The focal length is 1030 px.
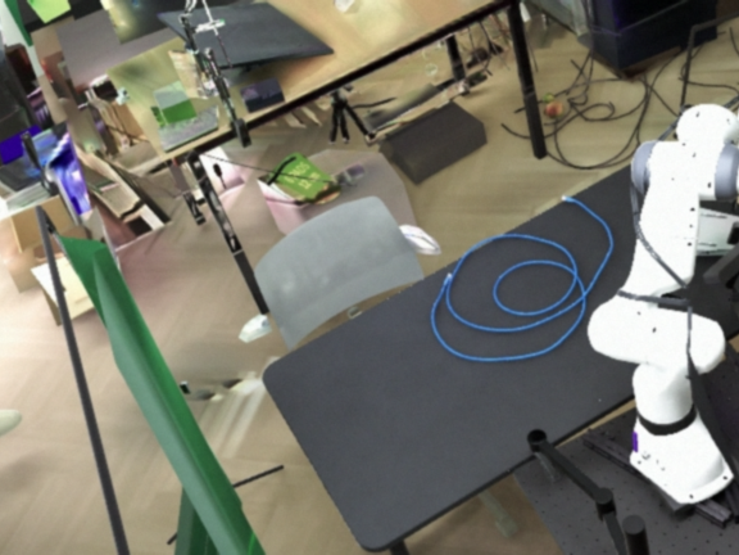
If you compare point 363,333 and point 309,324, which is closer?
point 363,333

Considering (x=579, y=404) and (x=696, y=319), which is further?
(x=579, y=404)

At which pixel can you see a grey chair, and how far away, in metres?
(343, 257), 3.082 metres

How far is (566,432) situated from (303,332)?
988 millimetres

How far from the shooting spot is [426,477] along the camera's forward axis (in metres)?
2.344

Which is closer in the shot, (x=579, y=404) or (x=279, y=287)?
(x=579, y=404)

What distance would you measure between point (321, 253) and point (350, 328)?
365 mm

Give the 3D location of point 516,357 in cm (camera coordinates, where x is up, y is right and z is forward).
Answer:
(-19.7, 36.0, 252.2)

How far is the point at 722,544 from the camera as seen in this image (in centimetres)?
200.0

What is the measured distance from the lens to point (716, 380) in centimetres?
228.8

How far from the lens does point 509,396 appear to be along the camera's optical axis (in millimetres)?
2448

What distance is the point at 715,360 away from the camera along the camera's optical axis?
6.079ft

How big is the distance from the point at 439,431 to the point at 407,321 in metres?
0.392

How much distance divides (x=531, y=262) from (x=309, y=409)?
708 millimetres

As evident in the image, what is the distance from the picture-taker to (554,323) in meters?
2.580

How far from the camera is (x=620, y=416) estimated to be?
7.518ft

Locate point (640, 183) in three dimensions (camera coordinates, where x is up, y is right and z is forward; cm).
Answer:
(18.1, 51.9, 196.0)

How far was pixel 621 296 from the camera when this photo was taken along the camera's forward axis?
192.0 cm

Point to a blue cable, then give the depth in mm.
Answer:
(565, 198), 2901 mm
